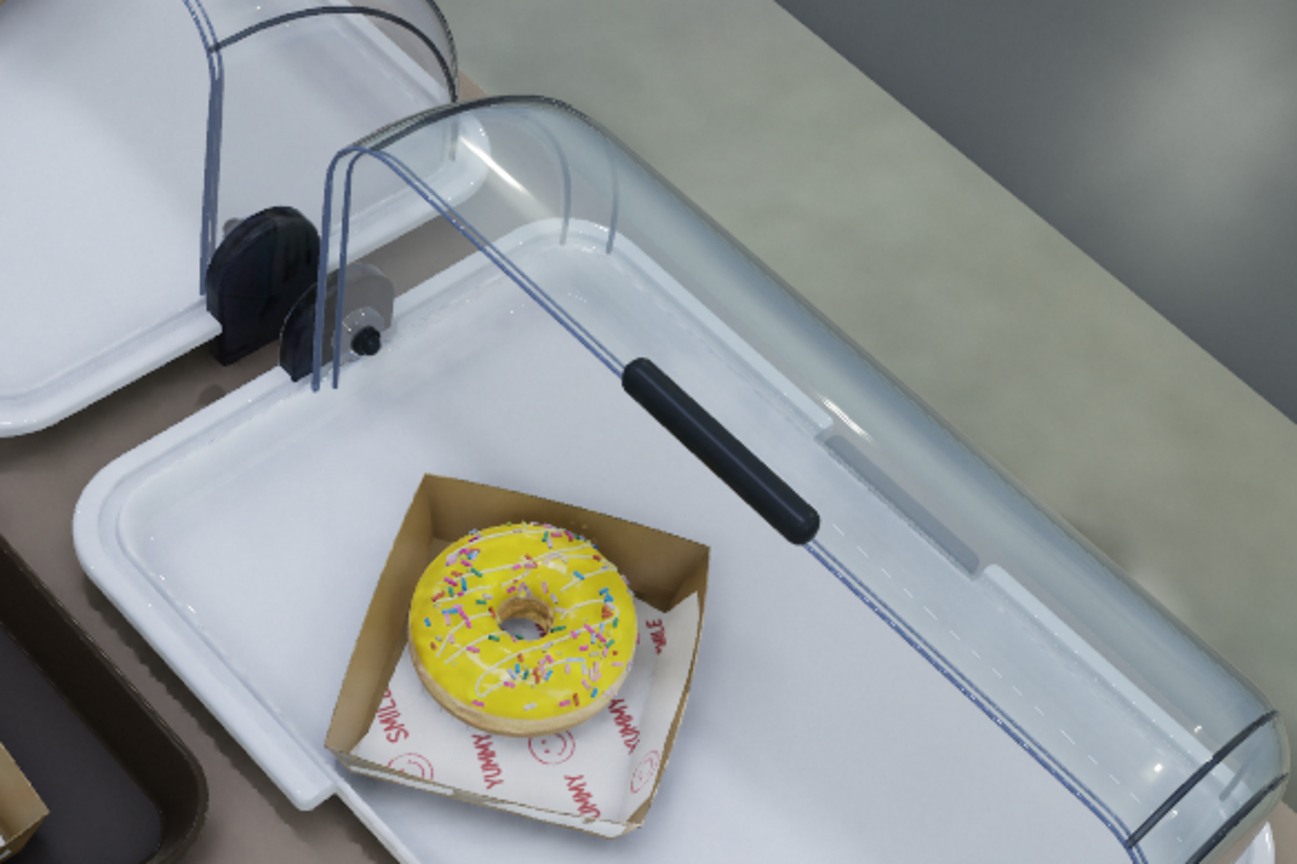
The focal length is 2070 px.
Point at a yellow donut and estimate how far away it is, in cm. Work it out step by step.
Position in the image: (505, 667)
Edges: (408, 629), (637, 629)
Size in pixels = 637 − 408 = 229 px
True size ≈ 9.5 cm
Distance from the camera = focal length × true size / size in pixels = 2070 × 9.5 / 229 = 85.9 cm
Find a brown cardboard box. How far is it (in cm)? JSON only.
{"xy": [682, 571], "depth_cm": 90.6}
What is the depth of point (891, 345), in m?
2.26
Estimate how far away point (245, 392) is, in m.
0.92
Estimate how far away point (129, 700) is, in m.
0.82
